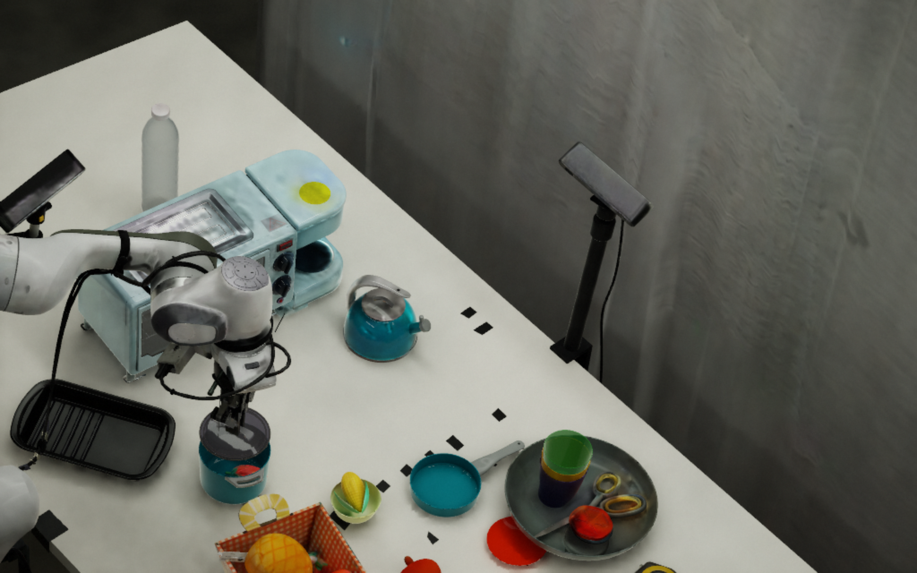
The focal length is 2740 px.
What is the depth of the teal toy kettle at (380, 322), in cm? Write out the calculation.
Real size ≈ 14.6 cm
Endpoints: (347, 293), (412, 350)
Size in the image = sqrt((412 - 347)^2 + (350 - 293)^2) = 86 px
Depth = focal length * real size / size in the image = 2740 * 14.6 / 86 = 465.2 cm
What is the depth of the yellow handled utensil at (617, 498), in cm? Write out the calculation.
Real size ≈ 9.4 cm
Endpoints: (592, 484), (642, 512)
Size in the image = sqrt((642 - 592)^2 + (512 - 484)^2) = 57 px
Depth = focal length * real size / size in the image = 2740 * 9.4 / 57 = 451.9 cm
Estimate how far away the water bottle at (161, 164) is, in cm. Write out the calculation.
Real size ≈ 6.3 cm
Endpoints: (141, 164), (178, 164)
Size in the image = 178 - 141 = 37 px
Depth = focal length * real size / size in the image = 2740 * 6.3 / 37 = 466.5 cm
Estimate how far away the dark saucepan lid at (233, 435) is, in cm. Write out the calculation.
Real size ≈ 11.1 cm
Endpoints: (199, 439), (270, 431)
Size in the image = sqrt((270 - 199)^2 + (439 - 431)^2) = 71 px
Depth = focal length * real size / size in the image = 2740 * 11.1 / 71 = 428.4 cm
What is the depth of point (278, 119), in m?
4.925
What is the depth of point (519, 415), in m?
4.507
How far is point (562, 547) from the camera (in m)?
4.311
